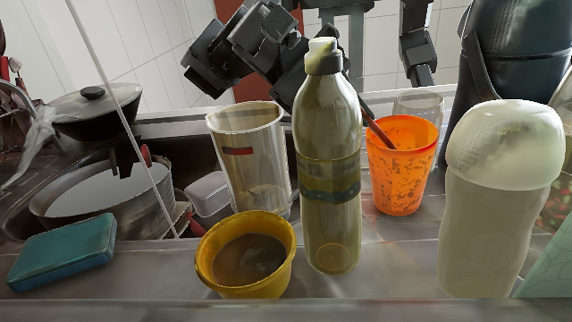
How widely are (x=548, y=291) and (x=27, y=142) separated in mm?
837

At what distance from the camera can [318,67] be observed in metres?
0.214

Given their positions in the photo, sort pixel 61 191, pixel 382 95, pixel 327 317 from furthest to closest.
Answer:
pixel 382 95, pixel 61 191, pixel 327 317

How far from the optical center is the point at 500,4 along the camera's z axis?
0.292 meters

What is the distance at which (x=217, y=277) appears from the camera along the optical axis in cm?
29.2

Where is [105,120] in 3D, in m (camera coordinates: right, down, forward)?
(-0.409, -0.092, 0.671)

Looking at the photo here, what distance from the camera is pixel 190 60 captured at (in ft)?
1.829

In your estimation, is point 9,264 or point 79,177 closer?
point 9,264

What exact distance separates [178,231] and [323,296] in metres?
0.403

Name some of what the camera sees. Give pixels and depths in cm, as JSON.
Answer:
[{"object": "baby bottle", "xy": [490, 227], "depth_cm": 22.5}, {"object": "orange cup", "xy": [405, 189], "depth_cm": 36.0}, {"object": "red utensil", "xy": [375, 130], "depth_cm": 32.8}, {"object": "plastic container", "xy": [206, 192], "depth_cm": 65.9}, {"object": "dish soap bottle", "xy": [327, 115], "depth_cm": 21.9}]

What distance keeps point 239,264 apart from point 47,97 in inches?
57.65

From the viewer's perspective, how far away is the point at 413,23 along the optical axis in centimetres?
94.5

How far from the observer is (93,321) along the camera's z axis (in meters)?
0.244

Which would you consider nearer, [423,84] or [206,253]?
[206,253]

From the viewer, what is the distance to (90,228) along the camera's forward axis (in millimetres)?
396

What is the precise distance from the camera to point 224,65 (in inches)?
19.76

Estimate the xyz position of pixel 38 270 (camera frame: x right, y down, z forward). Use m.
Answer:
(-0.285, 0.126, 0.341)

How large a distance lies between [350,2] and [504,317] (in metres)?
0.810
